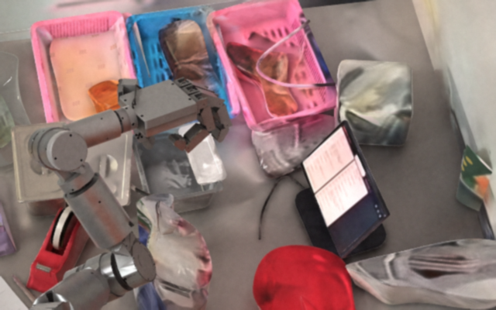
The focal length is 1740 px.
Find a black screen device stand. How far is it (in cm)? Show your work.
Location: (332, 213)
Edge pixels: (314, 149), (361, 252)
Span in pixels = sqrt((361 - 314)^2 + (252 - 149)^2) = 113 px
Physical span: about 22.4 cm
Depth = focal length * physical span / span in pixels = 1740 * 22.4 / 113 = 344.9 cm
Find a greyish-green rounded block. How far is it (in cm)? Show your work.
Location: (365, 105)
Edge pixels: (371, 144), (376, 61)
Span in pixels = sqrt((376 - 371)^2 + (144 - 61)^2) = 83 px
Physical span: about 17.2 cm
Depth = focal length * physical span / span in pixels = 1740 * 17.2 / 83 = 360.6 cm
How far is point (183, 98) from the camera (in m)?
2.996
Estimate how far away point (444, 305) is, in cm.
339.9
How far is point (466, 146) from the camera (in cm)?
337.6
